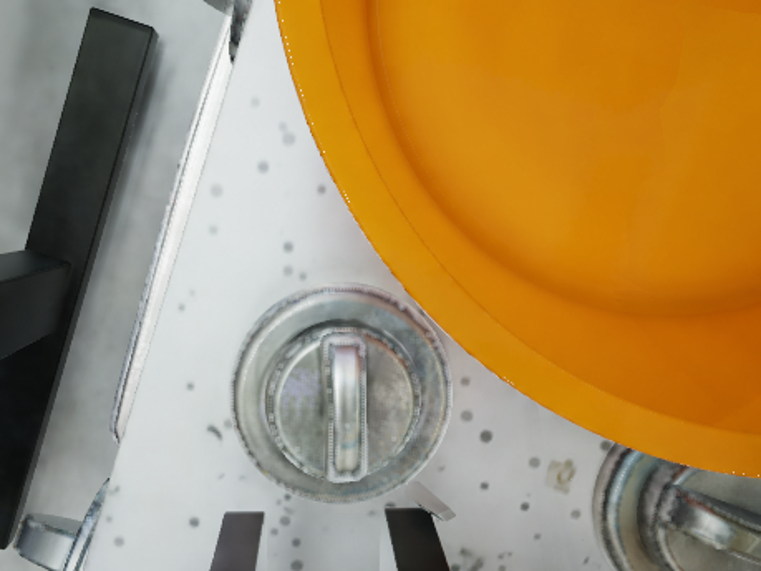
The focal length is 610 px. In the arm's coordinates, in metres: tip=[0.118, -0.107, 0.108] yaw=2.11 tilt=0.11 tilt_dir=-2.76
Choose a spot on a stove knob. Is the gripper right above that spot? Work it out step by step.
Stove knob: pixel (344, 374)
Spot straight below the gripper: (314, 457)
Offset right in the image ~ 0.005 m
Offset up in the image ~ 0.022 m
Image right, in the arm's axes = (cos(yaw), sin(yaw)) = (cos(2.11), sin(2.11)) = (-0.513, 0.858)
Image up, in the arm's axes = (-sin(yaw), cos(yaw)) = (-0.858, -0.513)
Move = offset right * image right + offset up * image up = 0.005 * (-0.513, 0.858) + 0.022 * (-0.858, -0.513) = (-0.021, -0.007) m
Goal = tip + move = (0.118, -0.107) + (-0.021, -0.007) = (0.097, -0.114) m
Distance to move = sqrt((-0.021)**2 + (-0.007)**2) = 0.022 m
Lined up (within 0.02 m)? 0.022 >= 0.02, so no
